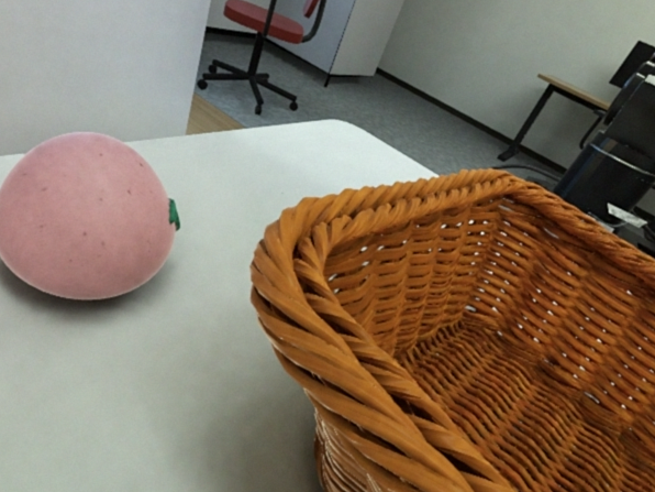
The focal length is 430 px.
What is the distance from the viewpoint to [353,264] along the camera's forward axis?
13.4 cm

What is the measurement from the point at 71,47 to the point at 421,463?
294mm

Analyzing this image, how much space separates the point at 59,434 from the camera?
0.13m

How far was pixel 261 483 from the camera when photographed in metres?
0.14

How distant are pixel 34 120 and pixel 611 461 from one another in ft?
1.16

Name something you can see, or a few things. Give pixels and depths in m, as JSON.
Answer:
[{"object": "pink peach", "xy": [68, 186], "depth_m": 0.150}]

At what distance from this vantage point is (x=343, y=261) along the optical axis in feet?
0.43

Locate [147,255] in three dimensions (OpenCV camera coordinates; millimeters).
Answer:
(-69, 4, 165)

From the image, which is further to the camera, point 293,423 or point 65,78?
point 65,78

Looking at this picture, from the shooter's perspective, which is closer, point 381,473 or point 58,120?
point 381,473

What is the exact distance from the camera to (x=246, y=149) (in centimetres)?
33.8

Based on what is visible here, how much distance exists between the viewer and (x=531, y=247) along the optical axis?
22.3 centimetres

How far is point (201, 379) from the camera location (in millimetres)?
165

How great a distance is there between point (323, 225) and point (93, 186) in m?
0.09

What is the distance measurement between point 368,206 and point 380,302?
0.140 feet

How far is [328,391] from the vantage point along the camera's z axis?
3.14 inches

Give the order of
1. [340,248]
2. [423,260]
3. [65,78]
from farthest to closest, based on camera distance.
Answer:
[65,78] → [423,260] → [340,248]

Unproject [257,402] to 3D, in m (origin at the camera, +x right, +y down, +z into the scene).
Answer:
(-0.027, 0.060, 0.165)
